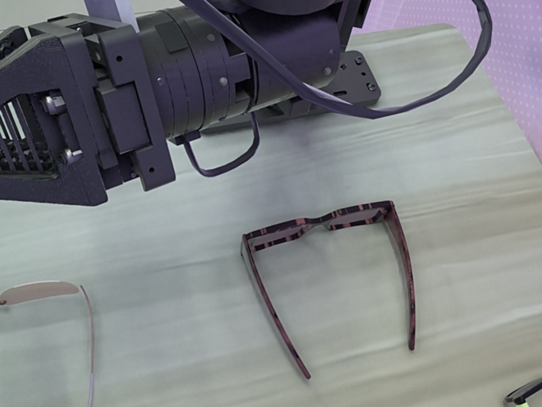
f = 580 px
(1) From the camera, how far is the tinted glasses @ 28,290?
Solution: 0.460 m
(2) Depth reading at the black sunglasses @ 532,387?
Solution: 0.453 m
(3) Q: distance between the tortoiseshell glasses @ 376,215 and the tinted glasses @ 28,290?
Solution: 0.308 m
(4) Looking at this photo, is the spot at pixel 221,8 farther from the camera than the tortoiseshell glasses @ 376,215? Reply YES or NO.
Solution: NO
(5) Of the two, the spot at pixel 269,137 and the spot at pixel 131,295, which one is farther back?
Solution: the spot at pixel 269,137
(6) For this image, determine the depth of the spot at pixel 111,319.
Solution: 0.477 m
(7) Distance, the black sunglasses @ 532,387 to the spot at pixel 111,319?
Solution: 0.340 m
(8) What's the camera depth reading for the spot at pixel 463,235?
Solution: 0.555 m
